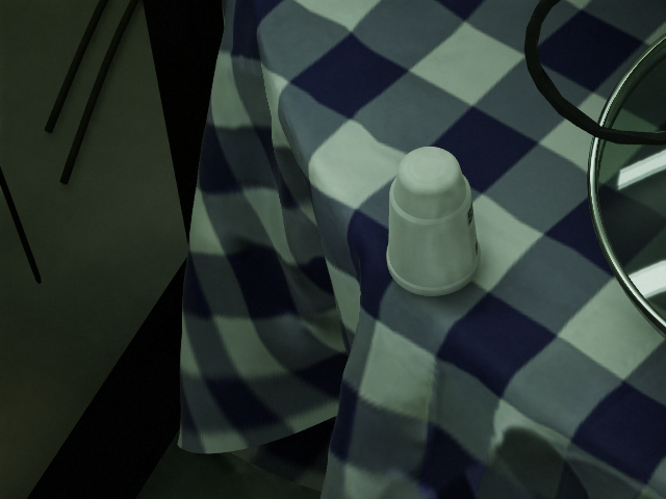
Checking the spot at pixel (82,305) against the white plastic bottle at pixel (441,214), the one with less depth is the white plastic bottle at pixel (441,214).
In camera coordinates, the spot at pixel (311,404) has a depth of 1.60 m.
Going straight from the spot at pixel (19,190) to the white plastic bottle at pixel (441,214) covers 1.11 m.
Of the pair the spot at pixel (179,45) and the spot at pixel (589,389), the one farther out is the spot at pixel (179,45).
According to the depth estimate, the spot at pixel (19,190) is 2.29 m from the camera.
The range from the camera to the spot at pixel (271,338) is 1.54 m.
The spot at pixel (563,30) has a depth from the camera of 1.36 m.
